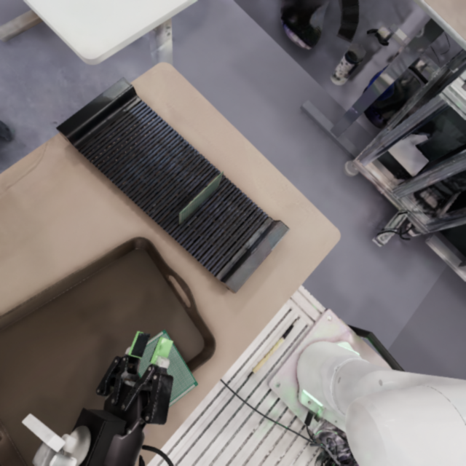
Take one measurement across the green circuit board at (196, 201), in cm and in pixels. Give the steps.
Physical span ≈ 12.4 cm
Opposite edges: (179, 219), (222, 177)
Span in the image = sqrt((222 - 179)^2 + (219 - 177)^2) = 60 px
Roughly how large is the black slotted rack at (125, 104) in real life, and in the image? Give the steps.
Physical span ≈ 48.0 cm
Opposite edges: (88, 103), (262, 262)
Span in the image = sqrt((262 - 88)^2 + (262 - 103)^2) = 236 px
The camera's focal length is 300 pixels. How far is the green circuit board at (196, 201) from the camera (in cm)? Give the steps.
Distance = focal length * physical span / span in the image = 300 * 12.4 / 60 = 62.0 cm
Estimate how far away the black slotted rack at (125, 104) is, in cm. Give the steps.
Distance = focal length * physical span / span in the image = 300 * 48.0 / 236 = 61.0 cm
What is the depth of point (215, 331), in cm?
60.9
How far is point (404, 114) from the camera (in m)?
1.757
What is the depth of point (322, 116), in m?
1.783
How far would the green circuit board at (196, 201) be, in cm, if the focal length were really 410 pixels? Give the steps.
Distance = focal length * physical span / span in the image = 410 * 12.4 / 60 = 84.7 cm
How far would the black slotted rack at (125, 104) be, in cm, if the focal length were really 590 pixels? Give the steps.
Distance = focal length * physical span / span in the image = 590 * 48.0 / 236 = 120.0 cm
